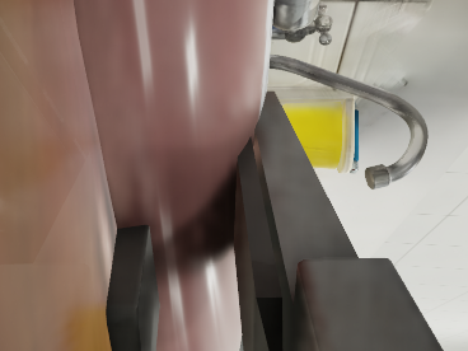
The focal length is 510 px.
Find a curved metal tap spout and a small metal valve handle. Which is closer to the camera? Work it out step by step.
Curved metal tap spout: pixel (407, 162), depth ≈ 49.6 cm
Small metal valve handle: pixel (323, 20), depth ≈ 58.9 cm
Comparison: 49.6 < 58.9
Closer: curved metal tap spout
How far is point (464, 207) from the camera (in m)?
1.183
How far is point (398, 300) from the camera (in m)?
0.033
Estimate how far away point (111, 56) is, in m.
0.037
